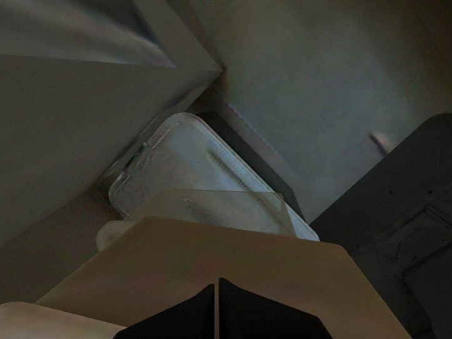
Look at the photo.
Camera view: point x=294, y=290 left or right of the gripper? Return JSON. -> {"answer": "right"}
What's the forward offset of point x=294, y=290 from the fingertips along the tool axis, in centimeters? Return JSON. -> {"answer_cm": 3.5}
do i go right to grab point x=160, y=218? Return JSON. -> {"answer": false}
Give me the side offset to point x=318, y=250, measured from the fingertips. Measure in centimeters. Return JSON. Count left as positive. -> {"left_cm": -9.5}
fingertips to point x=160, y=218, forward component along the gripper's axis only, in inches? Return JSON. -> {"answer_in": 4.8}
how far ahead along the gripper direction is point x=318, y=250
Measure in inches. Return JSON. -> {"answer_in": 3.3}
